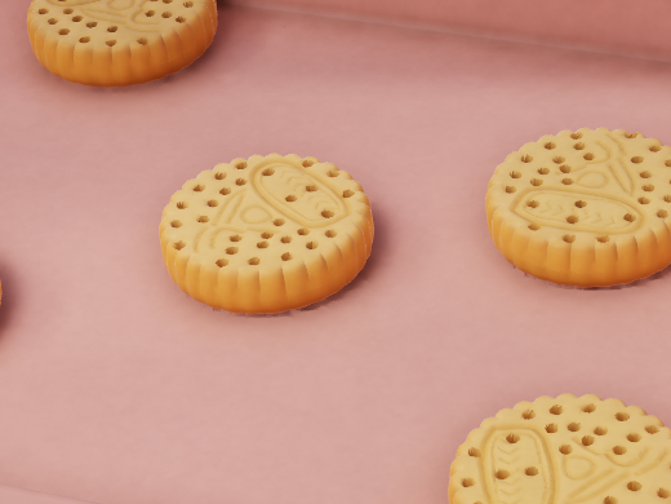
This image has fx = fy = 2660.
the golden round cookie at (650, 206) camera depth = 60cm
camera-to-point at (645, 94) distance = 66cm
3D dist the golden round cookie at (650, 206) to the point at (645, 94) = 6cm
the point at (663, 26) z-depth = 67cm
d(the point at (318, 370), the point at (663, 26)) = 14cm
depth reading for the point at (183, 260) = 60cm
